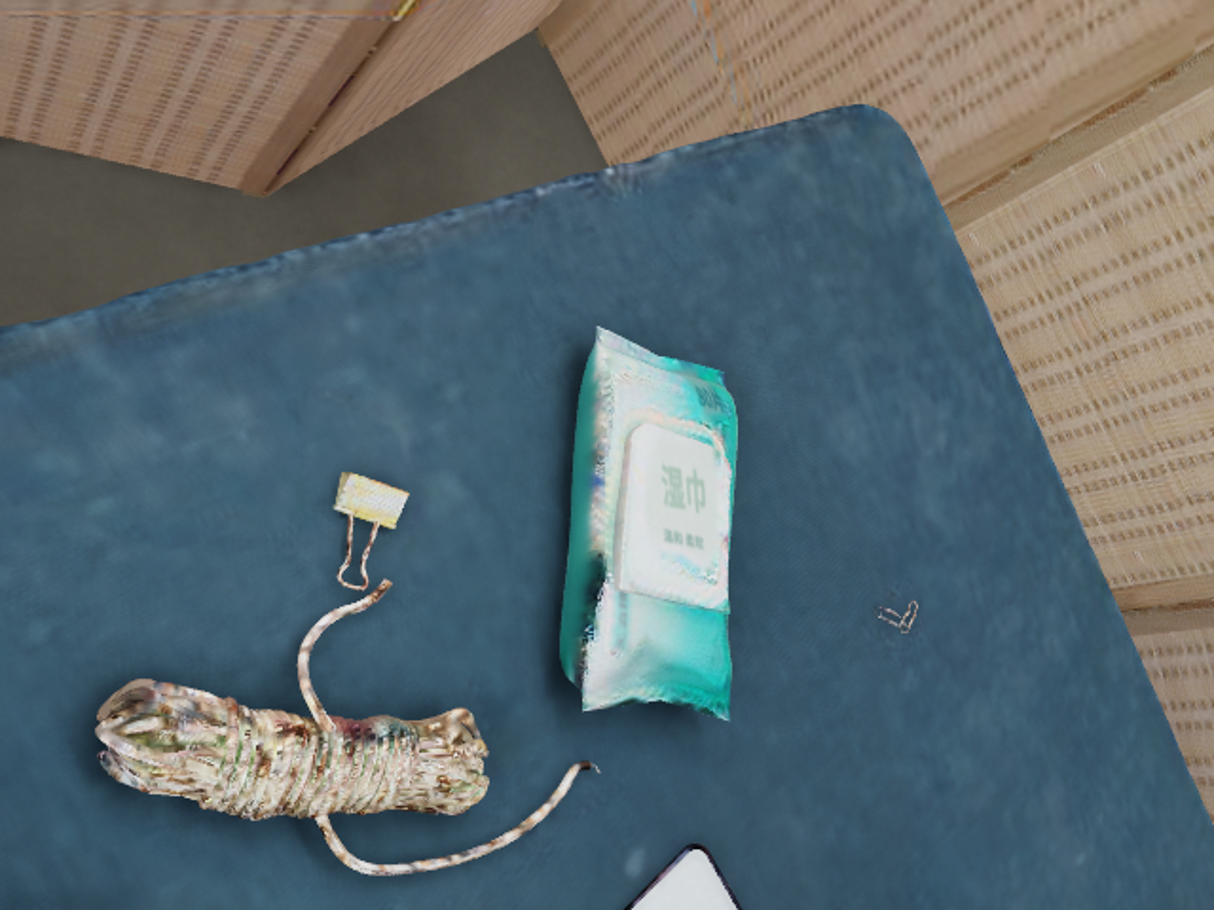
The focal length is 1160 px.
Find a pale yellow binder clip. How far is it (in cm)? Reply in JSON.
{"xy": [351, 486], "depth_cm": 56.0}
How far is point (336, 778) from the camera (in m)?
0.49
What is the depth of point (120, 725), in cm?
45.9
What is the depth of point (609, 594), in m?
0.58
